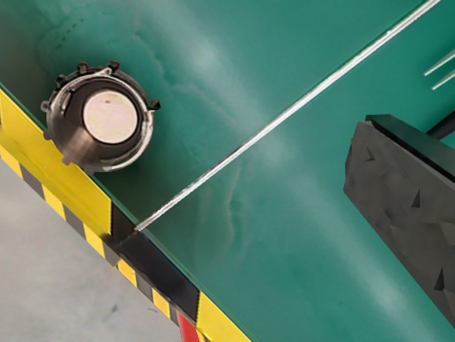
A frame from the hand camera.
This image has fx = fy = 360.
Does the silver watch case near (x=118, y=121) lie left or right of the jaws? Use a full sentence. The lateral correction needed for the silver watch case near (x=118, y=121) is to the left.
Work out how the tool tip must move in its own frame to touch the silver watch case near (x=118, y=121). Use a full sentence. Using the gripper's own axes, the move from the fingertips to the silver watch case near (x=118, y=121) is 2.5 centimetres to the left, 2.8 centimetres down and 10.0 centimetres forward.
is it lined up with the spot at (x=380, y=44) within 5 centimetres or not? No.
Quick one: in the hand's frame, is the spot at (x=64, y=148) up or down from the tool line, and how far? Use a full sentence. The gripper's vertical error to the spot at (x=64, y=148), expressed in its own frame, is 3.9 centimetres down.
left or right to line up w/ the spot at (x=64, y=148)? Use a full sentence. Measured against the claw, the spot at (x=64, y=148) lies left.
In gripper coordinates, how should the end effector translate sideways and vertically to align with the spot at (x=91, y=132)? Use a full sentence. To line the gripper up with the spot at (x=91, y=132) in its own frame, it should move 3.8 centimetres to the left and 3.4 centimetres down.
